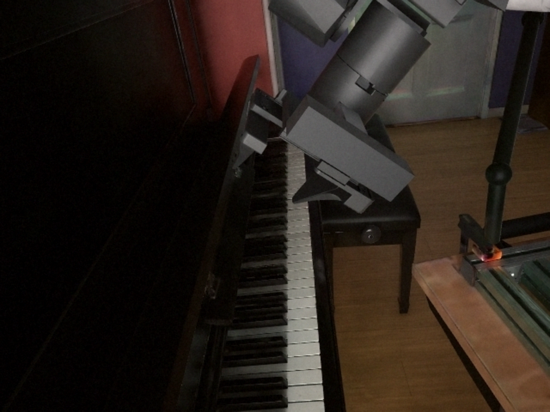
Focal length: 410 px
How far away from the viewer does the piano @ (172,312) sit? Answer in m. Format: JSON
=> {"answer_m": 0.366}
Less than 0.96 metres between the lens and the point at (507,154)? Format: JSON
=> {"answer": true}
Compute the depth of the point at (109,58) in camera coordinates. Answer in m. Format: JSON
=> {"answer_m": 0.708}
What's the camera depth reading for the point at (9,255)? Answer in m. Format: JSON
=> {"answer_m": 0.436}
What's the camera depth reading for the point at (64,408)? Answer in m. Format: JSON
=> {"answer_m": 0.484}
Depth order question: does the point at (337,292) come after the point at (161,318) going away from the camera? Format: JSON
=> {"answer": true}
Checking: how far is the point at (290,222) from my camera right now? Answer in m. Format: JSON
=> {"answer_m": 0.902}
